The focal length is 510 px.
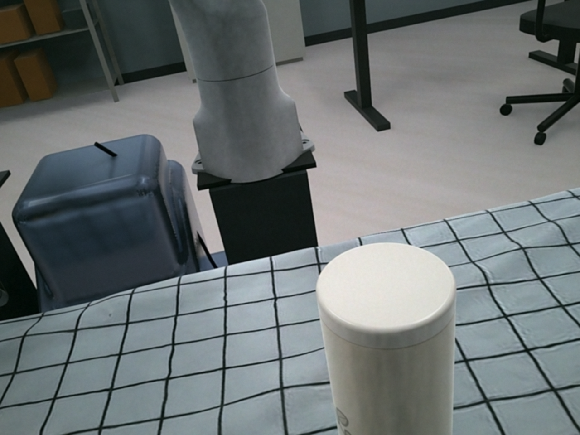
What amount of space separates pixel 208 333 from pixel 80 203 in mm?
340

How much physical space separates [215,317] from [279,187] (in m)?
0.280

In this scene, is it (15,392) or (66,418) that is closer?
(66,418)

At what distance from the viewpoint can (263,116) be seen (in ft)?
2.236

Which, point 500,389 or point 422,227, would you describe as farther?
point 422,227

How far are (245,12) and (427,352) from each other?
517 mm

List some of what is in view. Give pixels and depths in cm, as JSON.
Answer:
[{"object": "cream-white cylinder", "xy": [374, 405], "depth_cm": 23.3}]

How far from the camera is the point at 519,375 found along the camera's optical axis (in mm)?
377

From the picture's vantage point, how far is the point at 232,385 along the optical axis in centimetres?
40.9

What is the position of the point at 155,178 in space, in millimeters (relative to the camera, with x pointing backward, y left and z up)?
(-729, 193, 55)

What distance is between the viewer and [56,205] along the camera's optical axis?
2.285 feet

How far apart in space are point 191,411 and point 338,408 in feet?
0.585

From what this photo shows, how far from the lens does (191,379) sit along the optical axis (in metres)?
0.422

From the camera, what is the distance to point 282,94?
2.324 ft

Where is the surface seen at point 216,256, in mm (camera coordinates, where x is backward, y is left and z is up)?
(-1197, 173, -91)

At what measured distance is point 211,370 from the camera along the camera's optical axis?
426 millimetres

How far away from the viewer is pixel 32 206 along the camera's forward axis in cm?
69.5

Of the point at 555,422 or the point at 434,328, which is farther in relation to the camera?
the point at 555,422
